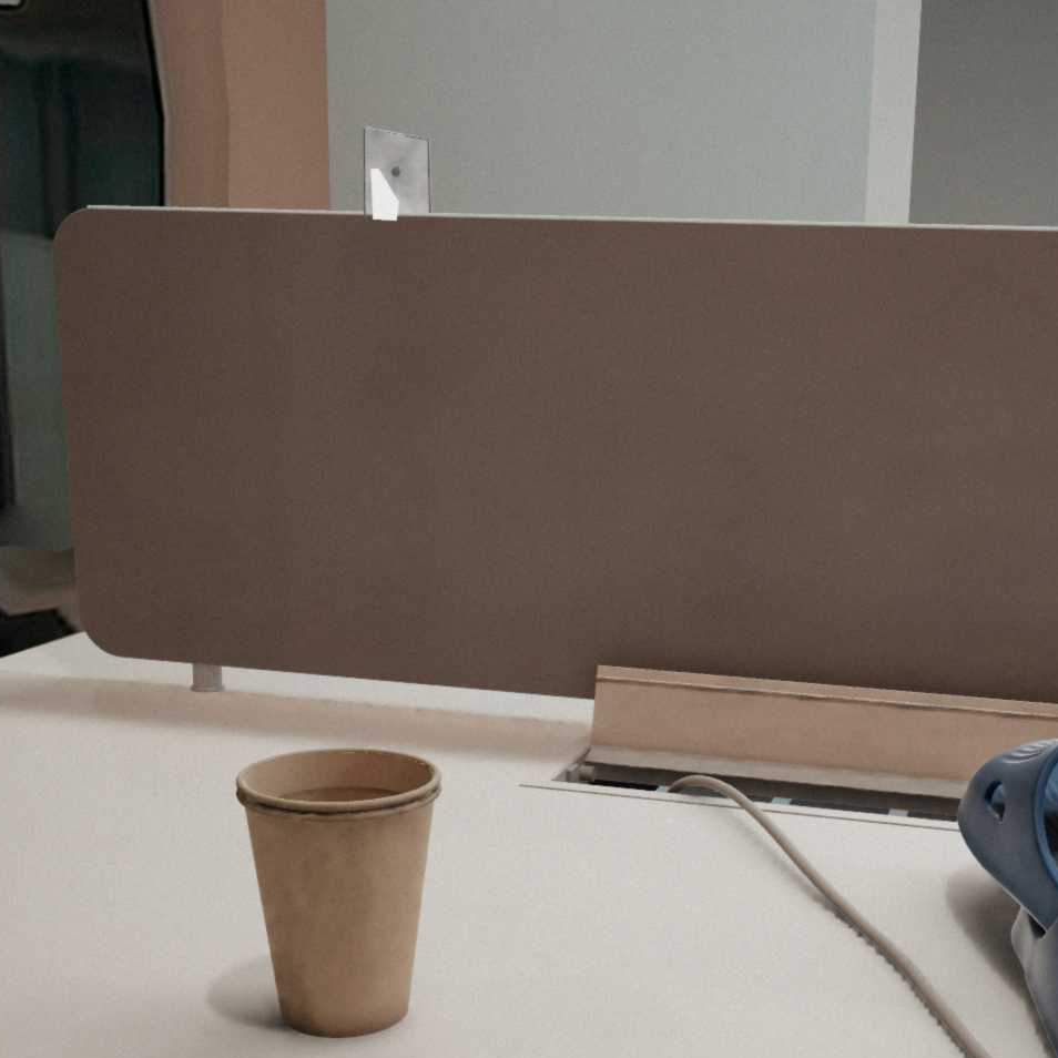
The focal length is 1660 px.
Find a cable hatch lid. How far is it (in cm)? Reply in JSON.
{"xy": [767, 715], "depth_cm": 108.8}
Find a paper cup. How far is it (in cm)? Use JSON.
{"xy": [317, 888], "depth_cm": 65.0}
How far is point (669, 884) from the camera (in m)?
0.862
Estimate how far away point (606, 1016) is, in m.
0.704
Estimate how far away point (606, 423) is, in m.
1.104
